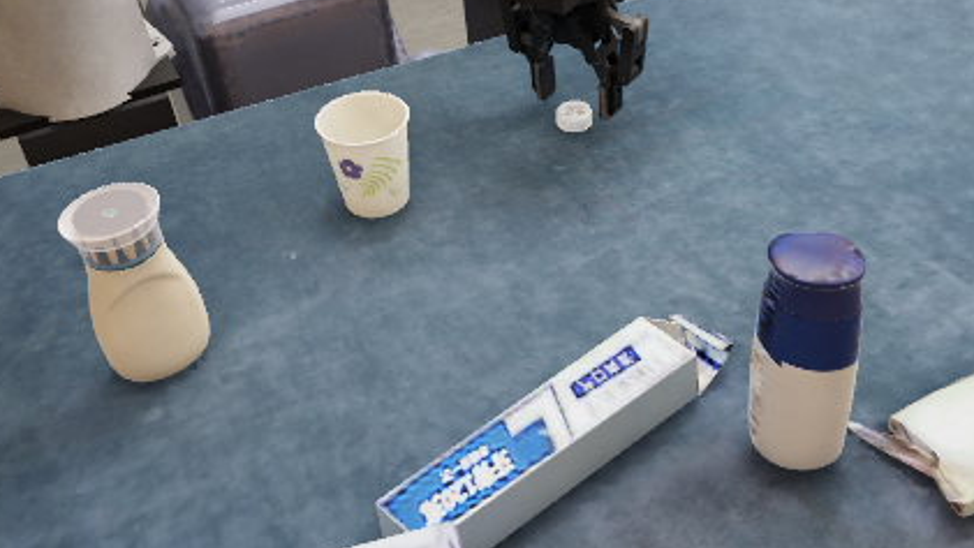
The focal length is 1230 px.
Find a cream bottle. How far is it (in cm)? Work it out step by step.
Position in the image: (126, 315)
Edges: (95, 331), (200, 296)
Size in pixels = √((200 − 95)² + (331 − 296)²) = 111 px
Physical size ≈ 7.4 cm
Distance from the camera = focal length × physical size / size in pixels = 1230 × 7.4 / 111 = 82.0 cm
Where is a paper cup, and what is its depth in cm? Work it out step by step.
Position in the image: (366, 158)
Edges: (362, 92), (362, 216)
Size in pixels = 216 − 92 = 124 px
Physical size ≈ 10.3 cm
Distance from the camera = focal length × physical size / size in pixels = 1230 × 10.3 / 124 = 102.2 cm
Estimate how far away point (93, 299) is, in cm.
83.6
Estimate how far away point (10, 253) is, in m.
1.006
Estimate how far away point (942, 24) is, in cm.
120.8
